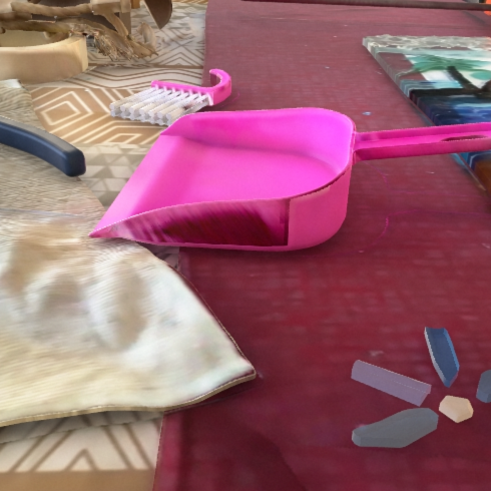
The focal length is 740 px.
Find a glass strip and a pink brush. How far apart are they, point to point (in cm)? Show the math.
Glass strip: pixel (405, 433), depth ~ 22.4 cm
Pink brush: pixel (164, 102), depth ~ 48.5 cm
Offset across the image ~ 20.4 cm
Depth offset = 48.5 - 22.4 = 26.1 cm
Straight-line distance = sqrt(offset across the image**2 + depth offset**2) = sqrt(20.4**2 + 26.1**2) = 33.1 cm
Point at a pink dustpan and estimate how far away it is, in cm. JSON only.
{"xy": [202, 162], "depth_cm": 40.7}
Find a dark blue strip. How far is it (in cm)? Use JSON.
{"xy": [441, 340], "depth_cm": 26.9}
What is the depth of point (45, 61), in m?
0.524
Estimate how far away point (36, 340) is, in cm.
25.7
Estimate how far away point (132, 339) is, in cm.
26.3
